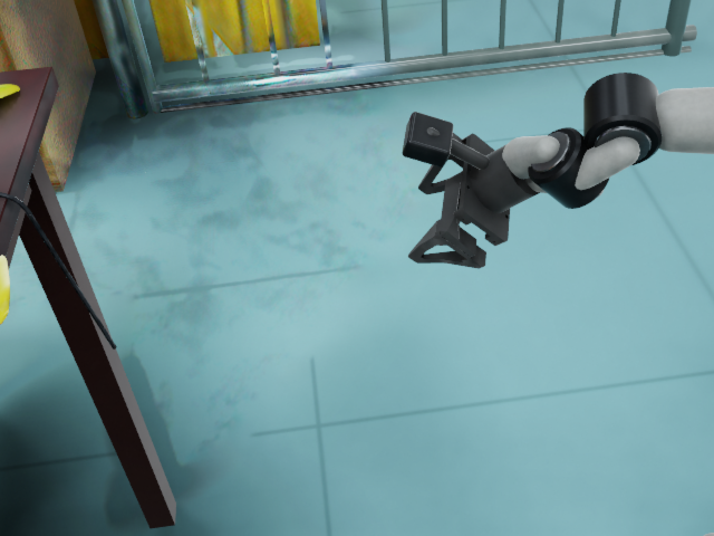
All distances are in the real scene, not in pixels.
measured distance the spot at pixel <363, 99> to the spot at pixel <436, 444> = 1.14 m
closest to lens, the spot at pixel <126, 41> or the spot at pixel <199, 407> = The spot at pixel <199, 407>
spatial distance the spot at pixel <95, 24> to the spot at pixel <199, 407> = 1.43 m
